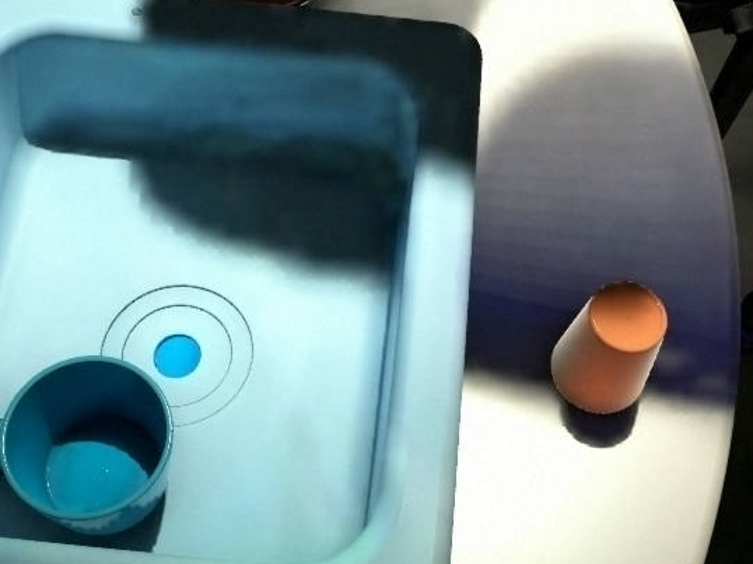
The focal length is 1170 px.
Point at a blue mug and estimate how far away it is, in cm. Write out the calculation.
Position in the image: (77, 476)
Endpoints: (14, 397), (166, 484)
Size in pixels = sqrt((166 - 14)^2 + (484 - 397)^2) = 175 px
Physical size ≈ 5.9 cm
Depth = focal length * physical size / size in pixels = 1170 * 5.9 / 175 = 39.4 cm
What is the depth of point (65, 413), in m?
0.43
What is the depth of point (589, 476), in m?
0.48
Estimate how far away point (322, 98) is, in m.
0.47
